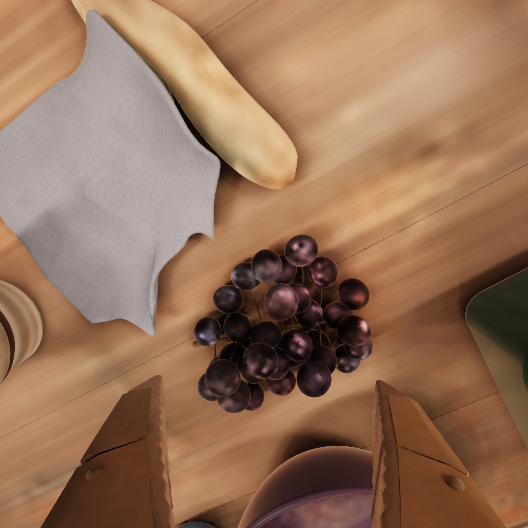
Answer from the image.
Q1. I need to know whether the grey cloth @ (129, 181) is less than 200 millimeters from the hand's fingertips. Answer yes or no.
A1. Yes

Q2. how much further does the gripper need to advance to be level with the dark red grapes @ (284, 304)
Measure in millimeters.
A2. 6 millimeters

Q3. tcp to the spot at (39, 262) along the approach axis, how far
Measure in millimeters.
A3. 53 millimeters

Q4. What's the left-right and up-down distance between where the gripper is pointing and the dark red grapes @ (284, 304)? Measure in millimeters.
A4. Right 7 millimeters; up 44 millimeters

Q5. which direction should the robot hand go, and how much, to face the spot at (39, 262) straight on
Measure in millimeters.
A5. Left 152 millimeters; up 54 millimeters

Q6. Determine whether the spot at (9, 352) is within 300 millimeters of the end-effector fingertips. Answer yes or no.
A6. Yes

